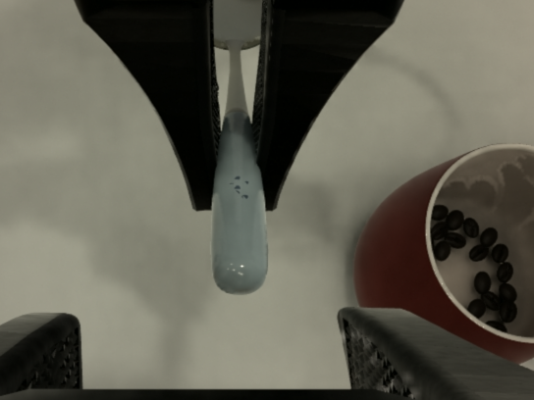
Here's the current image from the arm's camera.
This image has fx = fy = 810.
> to point at the spoon how must the gripper move in left right and up down
(Unit: m)
right: 0.002 m / up: 0.005 m
> What is the depth value of the coffee beans located at (475, 309)? (Unit: m)
~0.374 m
> Which one are the fingertips closer to: the spot at pixel (92, 321) or the spot at pixel (396, 30)?
the spot at pixel (92, 321)
